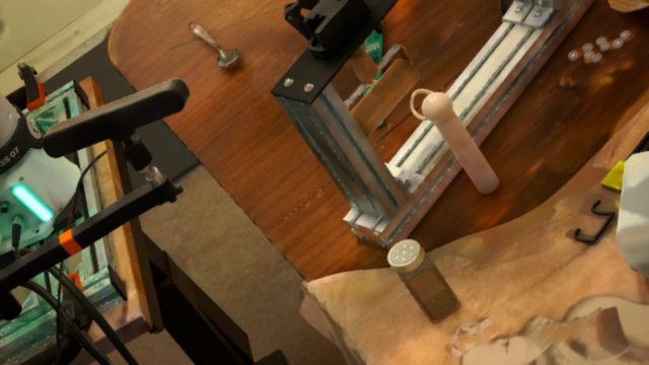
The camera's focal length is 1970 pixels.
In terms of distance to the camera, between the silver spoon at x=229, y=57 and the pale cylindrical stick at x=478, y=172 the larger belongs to the silver spoon.
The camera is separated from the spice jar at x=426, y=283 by 7.9 ft.
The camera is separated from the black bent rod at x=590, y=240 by 7.9 ft.
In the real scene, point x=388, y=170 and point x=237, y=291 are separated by 4.7 ft, point to point.
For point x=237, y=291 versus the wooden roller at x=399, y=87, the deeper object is point x=237, y=291.
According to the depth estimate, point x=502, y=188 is 8.4 ft from the camera.
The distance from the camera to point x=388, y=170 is 8.3 ft.
